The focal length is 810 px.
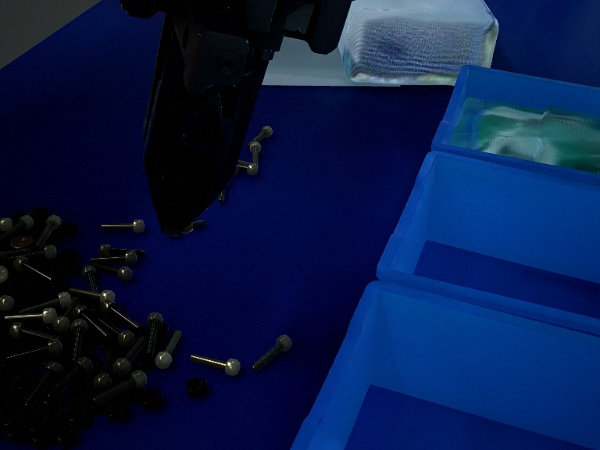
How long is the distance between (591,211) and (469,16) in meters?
0.198

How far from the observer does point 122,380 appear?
301 mm

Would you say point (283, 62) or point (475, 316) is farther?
point (283, 62)

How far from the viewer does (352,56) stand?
0.500m

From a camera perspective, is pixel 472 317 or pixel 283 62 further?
pixel 283 62

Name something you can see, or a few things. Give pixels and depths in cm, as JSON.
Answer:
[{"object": "green packet", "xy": [553, 127], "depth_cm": 40.2}, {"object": "screw", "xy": [229, 366], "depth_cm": 30.5}]

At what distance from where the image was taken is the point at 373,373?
30.2 cm

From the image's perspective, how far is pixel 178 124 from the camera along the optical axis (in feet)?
0.752

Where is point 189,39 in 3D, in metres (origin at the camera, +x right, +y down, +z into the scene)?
(-0.025, -0.042, 0.182)

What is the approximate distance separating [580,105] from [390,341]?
0.203 m

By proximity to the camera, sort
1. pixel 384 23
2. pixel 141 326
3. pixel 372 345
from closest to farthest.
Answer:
1. pixel 372 345
2. pixel 141 326
3. pixel 384 23

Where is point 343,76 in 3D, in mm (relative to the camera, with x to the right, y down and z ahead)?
(28, -96, 524)

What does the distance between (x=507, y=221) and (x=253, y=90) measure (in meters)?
0.169

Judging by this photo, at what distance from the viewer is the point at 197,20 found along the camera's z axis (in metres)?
0.187

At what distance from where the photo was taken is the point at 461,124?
40.4cm

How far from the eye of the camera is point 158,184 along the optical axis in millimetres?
245

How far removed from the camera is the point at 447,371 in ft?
0.950

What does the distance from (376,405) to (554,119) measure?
19.3 centimetres
